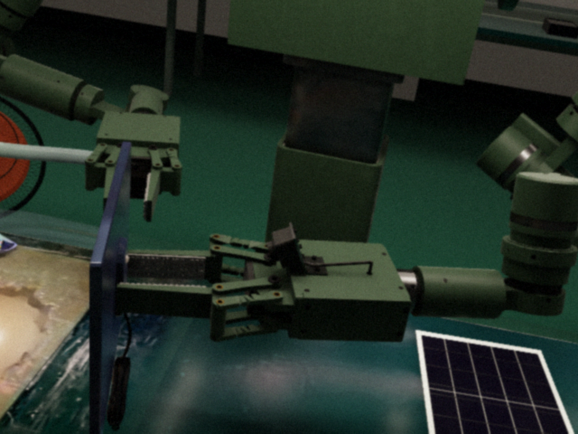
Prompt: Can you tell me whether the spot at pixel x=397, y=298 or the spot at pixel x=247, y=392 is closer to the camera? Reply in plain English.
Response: The spot at pixel x=397, y=298 is closest.

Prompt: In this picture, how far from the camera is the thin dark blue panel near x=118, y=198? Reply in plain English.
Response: Roughly 490 millimeters.

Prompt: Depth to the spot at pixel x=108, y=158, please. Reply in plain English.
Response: Approximately 697 millimeters.

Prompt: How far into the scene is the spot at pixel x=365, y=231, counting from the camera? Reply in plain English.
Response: It's about 922 millimeters away.

